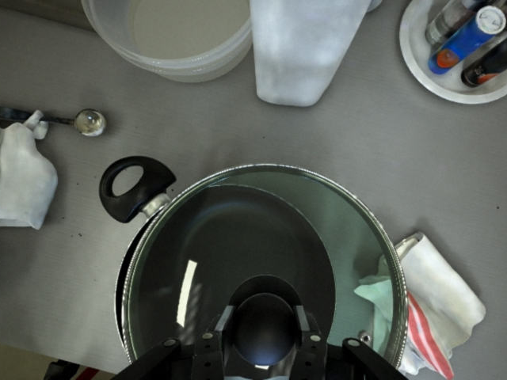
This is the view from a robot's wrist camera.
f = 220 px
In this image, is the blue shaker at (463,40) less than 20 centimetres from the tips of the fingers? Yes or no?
no

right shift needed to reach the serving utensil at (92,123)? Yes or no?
no

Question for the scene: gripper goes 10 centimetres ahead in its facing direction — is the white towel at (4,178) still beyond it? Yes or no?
yes

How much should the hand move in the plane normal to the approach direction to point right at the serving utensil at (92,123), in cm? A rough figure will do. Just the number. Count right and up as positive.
(-29, +22)

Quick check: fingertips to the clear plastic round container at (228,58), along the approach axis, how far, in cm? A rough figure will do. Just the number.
12

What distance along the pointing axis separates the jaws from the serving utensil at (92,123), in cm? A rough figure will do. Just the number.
17

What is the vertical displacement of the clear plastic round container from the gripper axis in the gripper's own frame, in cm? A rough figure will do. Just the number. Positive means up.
+30

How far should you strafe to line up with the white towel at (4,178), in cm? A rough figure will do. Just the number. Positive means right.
-39

